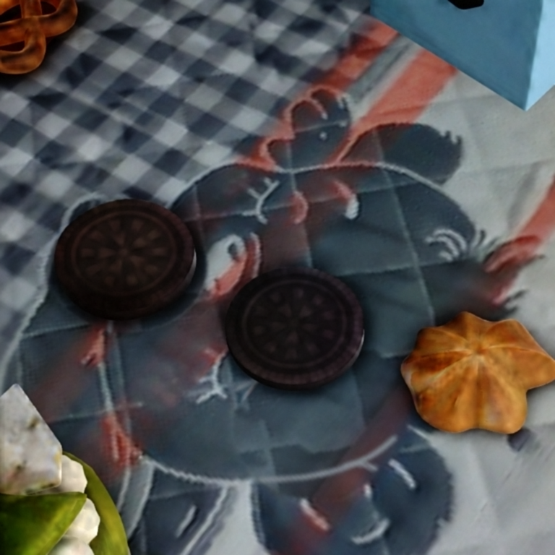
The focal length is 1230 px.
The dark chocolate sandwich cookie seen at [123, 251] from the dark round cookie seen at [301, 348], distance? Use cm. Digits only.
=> 7.1
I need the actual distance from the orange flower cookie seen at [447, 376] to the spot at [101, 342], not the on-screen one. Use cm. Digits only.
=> 11.3
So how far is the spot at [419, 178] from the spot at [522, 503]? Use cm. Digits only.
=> 12.5
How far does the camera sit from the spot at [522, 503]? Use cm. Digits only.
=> 36.6
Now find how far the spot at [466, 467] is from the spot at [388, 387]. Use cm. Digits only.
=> 3.6
